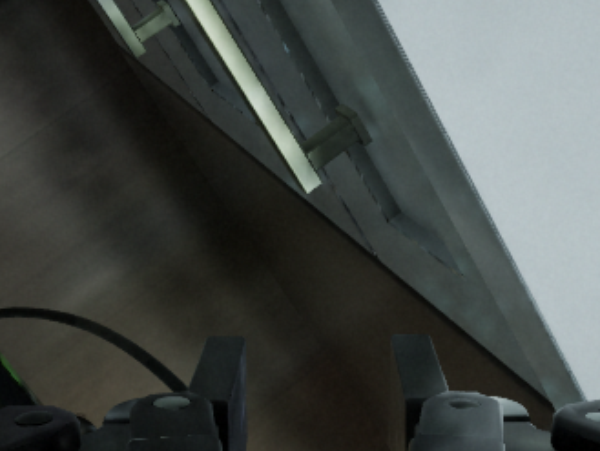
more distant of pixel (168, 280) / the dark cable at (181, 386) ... Pixel (168, 280).
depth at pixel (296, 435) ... 1.40 metres.
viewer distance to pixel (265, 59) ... 0.48 metres.
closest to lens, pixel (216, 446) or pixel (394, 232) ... Pixel (216, 446).
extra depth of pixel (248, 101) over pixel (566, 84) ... 0.13 metres.
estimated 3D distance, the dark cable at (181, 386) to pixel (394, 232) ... 0.25 metres.
